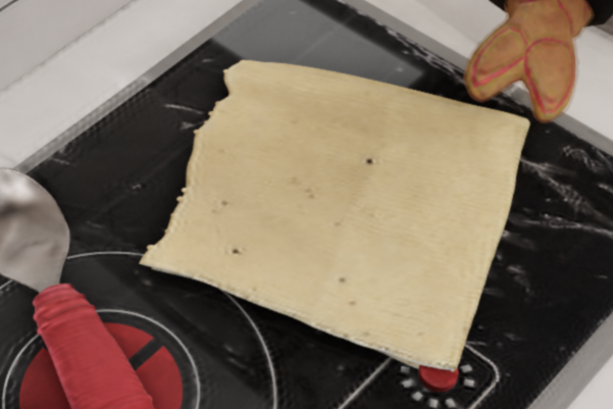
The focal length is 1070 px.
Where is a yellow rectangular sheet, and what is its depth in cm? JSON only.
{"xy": [304, 238], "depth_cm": 35.5}
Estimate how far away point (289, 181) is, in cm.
37.0
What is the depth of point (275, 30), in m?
0.425
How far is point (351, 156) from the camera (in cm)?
37.6
